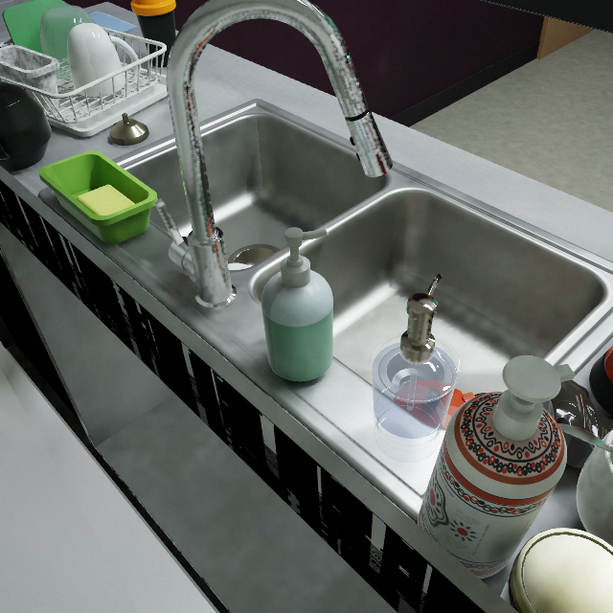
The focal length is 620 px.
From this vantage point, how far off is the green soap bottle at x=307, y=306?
64.4 centimeters.

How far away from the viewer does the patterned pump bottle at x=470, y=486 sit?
44.5 centimeters.

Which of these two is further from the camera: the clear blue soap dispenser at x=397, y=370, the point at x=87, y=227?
The point at x=87, y=227.

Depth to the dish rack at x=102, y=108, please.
120.7 centimeters.

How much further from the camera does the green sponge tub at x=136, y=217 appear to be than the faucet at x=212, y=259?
15.0 centimeters.

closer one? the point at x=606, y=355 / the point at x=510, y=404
The point at x=510, y=404.

